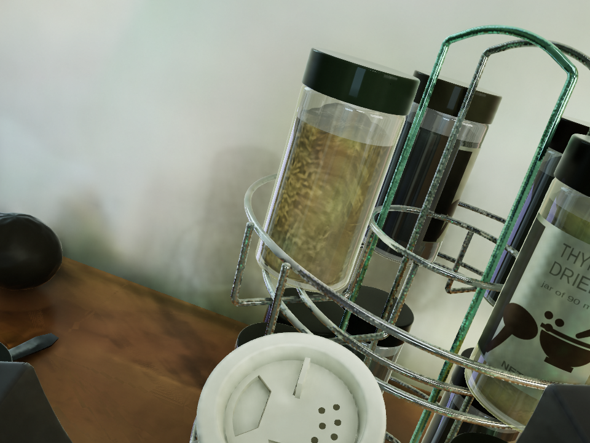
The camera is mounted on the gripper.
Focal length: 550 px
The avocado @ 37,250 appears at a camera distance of 40 centimeters.
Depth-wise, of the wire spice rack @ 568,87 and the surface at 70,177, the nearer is the wire spice rack @ 568,87.
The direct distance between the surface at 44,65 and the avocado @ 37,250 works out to 15 centimeters.
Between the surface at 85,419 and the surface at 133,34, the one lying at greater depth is the surface at 133,34.
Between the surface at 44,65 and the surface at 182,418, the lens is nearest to the surface at 182,418.
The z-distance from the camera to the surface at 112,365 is 37 centimeters.
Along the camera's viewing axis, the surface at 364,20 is 37 centimeters out.
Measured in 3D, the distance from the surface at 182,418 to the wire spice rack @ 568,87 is 28 centimeters.
